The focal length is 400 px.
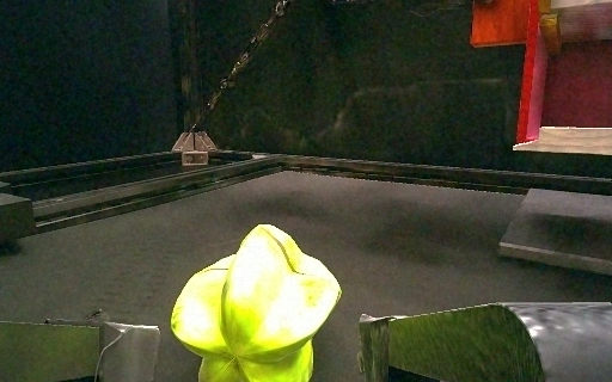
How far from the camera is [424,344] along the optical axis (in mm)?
67

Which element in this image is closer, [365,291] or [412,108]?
[365,291]

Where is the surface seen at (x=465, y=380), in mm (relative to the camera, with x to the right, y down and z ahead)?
(21, 25, 53)

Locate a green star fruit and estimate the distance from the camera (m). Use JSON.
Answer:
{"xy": [218, 313], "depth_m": 0.107}

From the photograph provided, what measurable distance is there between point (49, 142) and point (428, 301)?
0.465m

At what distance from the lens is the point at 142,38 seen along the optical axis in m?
0.551

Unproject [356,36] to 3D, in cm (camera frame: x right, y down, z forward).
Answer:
(6.0, -18.2, 47.1)

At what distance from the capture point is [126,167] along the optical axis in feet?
1.719

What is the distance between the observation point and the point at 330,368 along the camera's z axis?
13.7 cm

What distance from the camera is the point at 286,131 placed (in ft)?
1.790

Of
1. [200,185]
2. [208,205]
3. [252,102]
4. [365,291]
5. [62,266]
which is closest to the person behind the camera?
[365,291]

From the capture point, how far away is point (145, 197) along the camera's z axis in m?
0.360

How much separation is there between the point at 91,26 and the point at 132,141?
15.0cm

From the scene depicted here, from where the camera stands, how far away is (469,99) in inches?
16.61

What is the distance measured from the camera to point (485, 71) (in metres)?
0.409

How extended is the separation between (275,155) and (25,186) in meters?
0.284

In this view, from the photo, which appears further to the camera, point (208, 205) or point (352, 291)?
point (208, 205)

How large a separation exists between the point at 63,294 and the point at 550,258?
24.8cm
